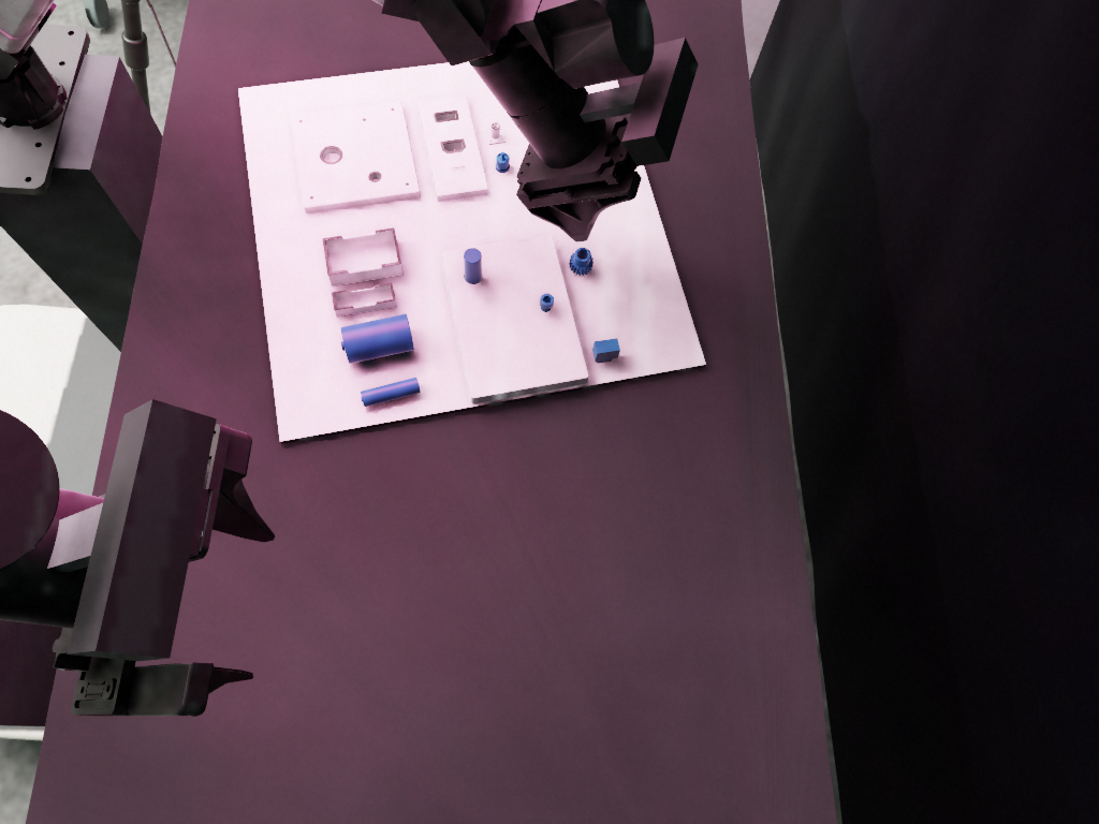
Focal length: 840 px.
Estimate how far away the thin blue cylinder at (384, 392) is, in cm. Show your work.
Real size ≈ 5.0 cm
Opposite edges: (361, 399), (418, 384)
Size in pixels = sqrt((418 - 361)^2 + (399 - 384)^2) = 59 px
Distance = focal length * real size / size in pixels = 840 * 5.0 / 59 = 71.2 cm
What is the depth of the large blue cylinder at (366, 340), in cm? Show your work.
Real size ≈ 6.2 cm
Opposite edges: (341, 346), (410, 331)
Size in pixels = sqrt((410 - 341)^2 + (346 - 331)^2) = 71 px
Distance = focal length * real size / size in pixels = 840 * 6.2 / 71 = 73.4 cm
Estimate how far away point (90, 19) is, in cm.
188.4
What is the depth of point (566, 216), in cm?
71.2
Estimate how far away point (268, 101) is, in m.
0.841
